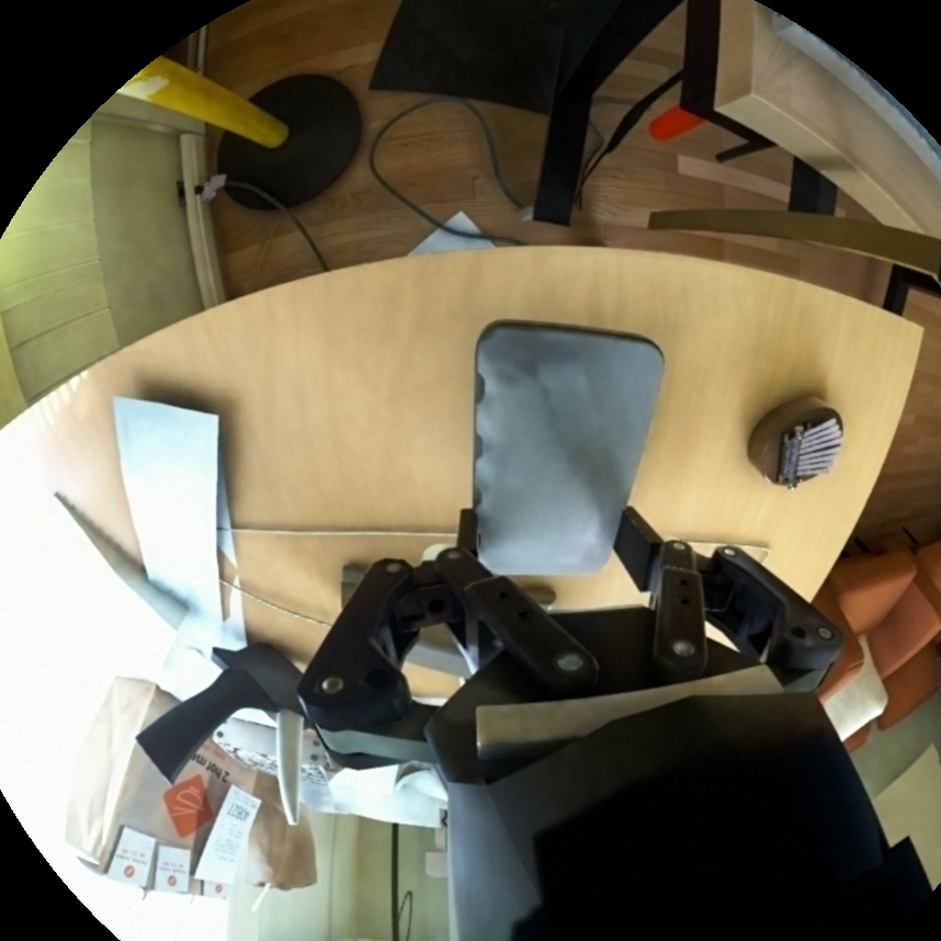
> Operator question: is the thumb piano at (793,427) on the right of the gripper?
Yes.
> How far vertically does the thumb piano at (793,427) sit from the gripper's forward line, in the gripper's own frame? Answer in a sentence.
To bring the jaws onto the thumb piano at (793,427) vertically in the wrist view, the gripper should travel 46 mm up.
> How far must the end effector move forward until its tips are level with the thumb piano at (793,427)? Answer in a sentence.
Projected onto the approach axis, the distance from the fingertips to the thumb piano at (793,427) comes to 11 mm.
